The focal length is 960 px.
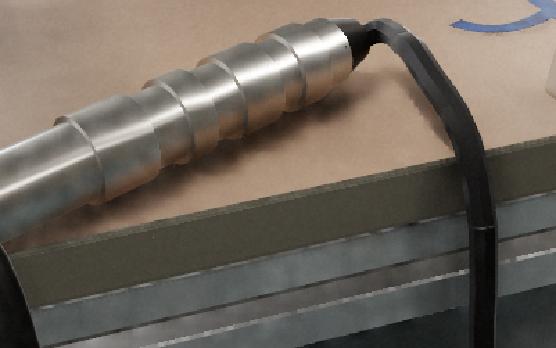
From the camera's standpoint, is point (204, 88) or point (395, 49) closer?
point (204, 88)

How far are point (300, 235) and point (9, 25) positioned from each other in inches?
8.08

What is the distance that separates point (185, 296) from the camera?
302 millimetres

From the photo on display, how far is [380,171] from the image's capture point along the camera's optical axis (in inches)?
11.85

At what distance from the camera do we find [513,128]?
1.048 feet

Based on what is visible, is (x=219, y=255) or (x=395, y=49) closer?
(x=219, y=255)

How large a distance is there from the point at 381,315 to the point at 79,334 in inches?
4.00

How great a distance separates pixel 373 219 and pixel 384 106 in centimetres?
5.0

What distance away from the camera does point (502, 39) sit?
0.383 meters

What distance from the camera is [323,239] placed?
12.05 inches

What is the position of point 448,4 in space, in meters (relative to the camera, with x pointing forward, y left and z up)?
(0.420, -0.074, 0.074)

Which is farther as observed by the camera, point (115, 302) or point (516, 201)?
point (516, 201)

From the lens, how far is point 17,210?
0.262 meters

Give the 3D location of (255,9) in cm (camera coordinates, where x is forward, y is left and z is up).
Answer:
(43.2, 1.0, 7.4)

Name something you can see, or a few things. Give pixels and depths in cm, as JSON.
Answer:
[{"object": "black cable", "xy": [442, 96], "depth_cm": 29.7}]

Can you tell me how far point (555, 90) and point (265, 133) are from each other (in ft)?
0.330

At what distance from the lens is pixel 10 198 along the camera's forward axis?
260mm

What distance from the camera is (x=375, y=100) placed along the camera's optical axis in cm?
34.4
